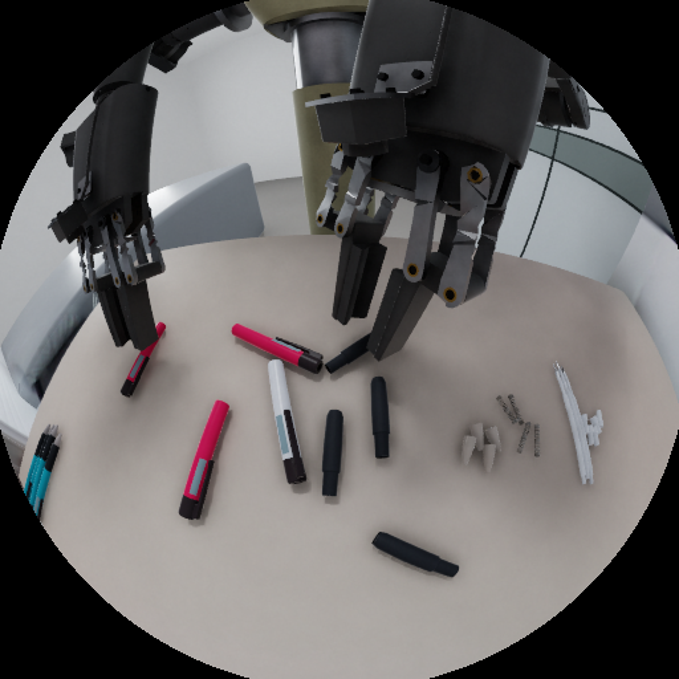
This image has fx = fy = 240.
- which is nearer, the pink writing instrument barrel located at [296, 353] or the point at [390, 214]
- the point at [390, 214]
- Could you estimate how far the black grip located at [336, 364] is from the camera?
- 15.9 cm
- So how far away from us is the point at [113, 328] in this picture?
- 14.9 cm
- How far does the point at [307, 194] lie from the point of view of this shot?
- 43.8 cm
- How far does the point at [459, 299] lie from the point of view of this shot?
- 8.4 cm
